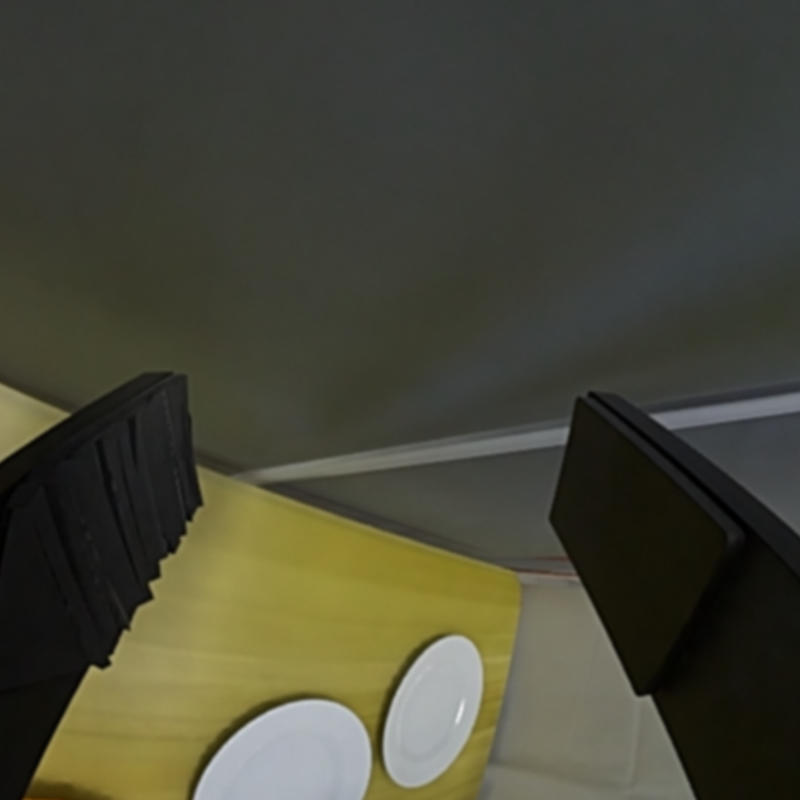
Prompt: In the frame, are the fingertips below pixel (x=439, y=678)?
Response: no

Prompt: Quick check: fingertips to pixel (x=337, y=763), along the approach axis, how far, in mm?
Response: 70 millimeters

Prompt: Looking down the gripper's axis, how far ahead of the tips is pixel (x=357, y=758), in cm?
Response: 7.7 centimeters

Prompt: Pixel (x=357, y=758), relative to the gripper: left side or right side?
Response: left

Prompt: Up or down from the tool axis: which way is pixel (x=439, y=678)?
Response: down

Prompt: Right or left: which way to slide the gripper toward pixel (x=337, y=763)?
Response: left

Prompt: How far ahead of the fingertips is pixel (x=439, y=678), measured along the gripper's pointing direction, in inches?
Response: 6.4 inches

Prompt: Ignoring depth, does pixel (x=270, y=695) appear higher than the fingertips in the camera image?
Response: no

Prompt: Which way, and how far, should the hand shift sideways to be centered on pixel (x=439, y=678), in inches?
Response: right: 1.8 inches

